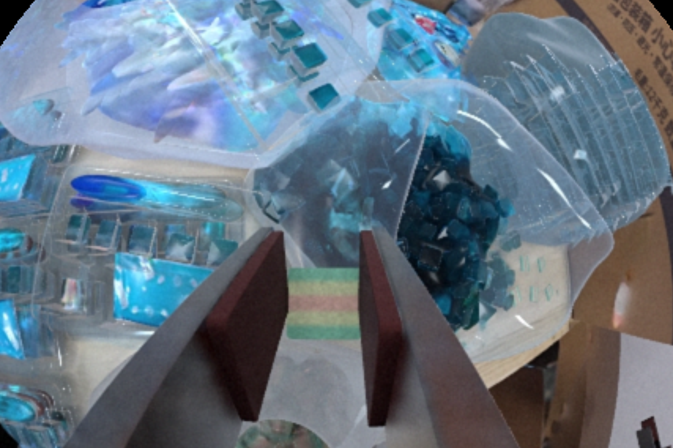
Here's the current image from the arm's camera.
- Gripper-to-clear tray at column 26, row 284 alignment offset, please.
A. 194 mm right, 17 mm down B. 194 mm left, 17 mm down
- B. 194 mm left, 17 mm down
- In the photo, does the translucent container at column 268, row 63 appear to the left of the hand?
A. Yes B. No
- A. Yes
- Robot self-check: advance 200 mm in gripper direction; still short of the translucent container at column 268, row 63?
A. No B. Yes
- A. No
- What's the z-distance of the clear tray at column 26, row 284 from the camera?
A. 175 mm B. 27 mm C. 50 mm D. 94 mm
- D. 94 mm
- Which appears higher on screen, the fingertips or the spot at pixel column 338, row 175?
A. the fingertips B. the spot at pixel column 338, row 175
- B. the spot at pixel column 338, row 175
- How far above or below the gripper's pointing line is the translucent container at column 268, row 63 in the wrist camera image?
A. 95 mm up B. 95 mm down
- A. 95 mm up
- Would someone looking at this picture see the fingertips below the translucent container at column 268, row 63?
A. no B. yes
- B. yes
